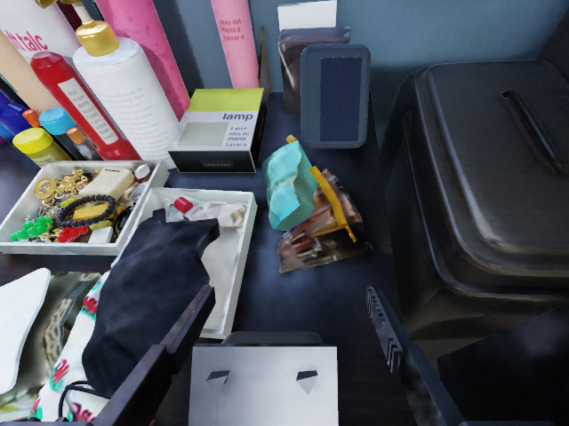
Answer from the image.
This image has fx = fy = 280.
Prompt: Determine the distance from the lamp box near [234, 144] to the white pump bottle near [126, 96]. Give it in centimetres. Answer in JSON.
Response: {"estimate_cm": 13.0}

Prompt: Does the white pump bottle near [126, 96] or the lamp box near [234, 144] sit farther from the camera? Answer in JSON.
Response: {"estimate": "lamp box"}

Prompt: How far off is the surface at [81, 187] from whoever took this picture in centimetres? Answer in JSON.
Response: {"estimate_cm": 40.5}

Prompt: What depth would a depth sensor at the camera report for the surface at [554, 207] in centimetres? Answer in JSON.
Response: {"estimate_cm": 26.7}

Prompt: which is nearer, the surface at [541, 229] or the surface at [431, 303]
Answer in JSON.
Response: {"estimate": "surface at [541, 229]"}

Prompt: Quick check: how far is the surface at [253, 49] from the surface at [541, 229] in centimetres? Answer in JSON.
Response: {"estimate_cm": 44.9}

Prompt: the depth at the surface at [283, 346] in centimetres? Answer in JSON.
Response: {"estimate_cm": 5.3}

